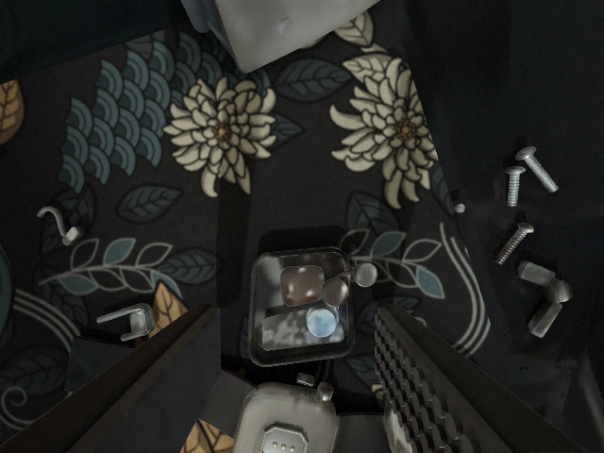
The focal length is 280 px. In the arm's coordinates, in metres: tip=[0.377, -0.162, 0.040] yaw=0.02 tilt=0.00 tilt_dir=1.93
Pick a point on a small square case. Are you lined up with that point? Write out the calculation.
Small square case: pixel (292, 326)
Where the gripper would land: (297, 328)
Error right in the picture ≈ -0.002 m
Error up in the picture ≈ 0.001 m
Picture right, in the arm's axes = (cos(yaw), sin(yaw)) = (cos(0.02), sin(0.02)) = (1.000, 0.020)
Picture up, in the arm's axes = (-sin(yaw), cos(yaw)) = (-0.020, 1.000)
Move = error right × picture right + error up × picture up = -0.002 × (1.000, 0.020) + 0.001 × (-0.020, 1.000) = (-0.002, 0.001) m
Goal = tip + move = (0.377, -0.162) + (-0.002, 0.001) = (0.375, -0.161) m
Length of the move = √((-0.002)² + 0.001²) = 0.002 m
Lined up (within 0.02 m)? 0.002 < 0.02, so yes
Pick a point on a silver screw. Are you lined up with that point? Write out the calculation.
Silver screw: pixel (522, 228)
Where the gripper would land: (297, 328)
Error right in the picture ≈ 0.078 m
Error up in the picture ≈ 0.032 m
Picture right, in the arm's axes = (cos(yaw), sin(yaw)) = (cos(0.02), sin(0.02)) = (1.000, 0.020)
Picture up, in the arm's axes = (-sin(yaw), cos(yaw)) = (-0.020, 1.000)
Move = error right × picture right + error up × picture up = 0.078 × (1.000, 0.020) + 0.032 × (-0.020, 1.000) = (0.077, 0.034) m
Goal = tip + move = (0.377, -0.162) + (0.077, 0.034) = (0.454, -0.128) m
Length of the move = √(0.077² + 0.034²) = 0.084 m
Lined up (within 0.02 m)? 0.084 ≥ 0.02, so no
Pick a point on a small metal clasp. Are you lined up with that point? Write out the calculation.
Small metal clasp: pixel (139, 320)
Where the gripper would land: (297, 328)
Error right in the picture ≈ -0.054 m
Error up in the picture ≈ 0.002 m
Picture right, in the arm's axes = (cos(yaw), sin(yaw)) = (cos(0.02), sin(0.02)) = (1.000, 0.020)
Picture up, in the arm's axes = (-sin(yaw), cos(yaw)) = (-0.020, 1.000)
Move = error right × picture right + error up × picture up = -0.054 × (1.000, 0.020) + 0.002 × (-0.020, 1.000) = (-0.054, 0.001) m
Goal = tip + move = (0.377, -0.162) + (-0.054, 0.001) = (0.323, -0.161) m
Length of the move = √((-0.054)² + 0.001²) = 0.054 m
Lined up (within 0.02 m)? 0.054 ≥ 0.02, so no
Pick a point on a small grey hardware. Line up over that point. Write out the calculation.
Small grey hardware: pixel (537, 273)
Where the gripper would land: (297, 328)
Error right in the picture ≈ 0.083 m
Error up in the picture ≈ 0.017 m
Picture right, in the arm's axes = (cos(yaw), sin(yaw)) = (cos(0.02), sin(0.02)) = (1.000, 0.020)
Picture up, in the arm's axes = (-sin(yaw), cos(yaw)) = (-0.020, 1.000)
Move = error right × picture right + error up × picture up = 0.083 × (1.000, 0.020) + 0.017 × (-0.020, 1.000) = (0.083, 0.019) m
Goal = tip + move = (0.377, -0.162) + (0.083, 0.019) = (0.460, -0.143) m
Length of the move = √(0.083² + 0.019²) = 0.085 m
Lined up before the move (within 0.02 m)? 0.085 ≥ 0.02, so no
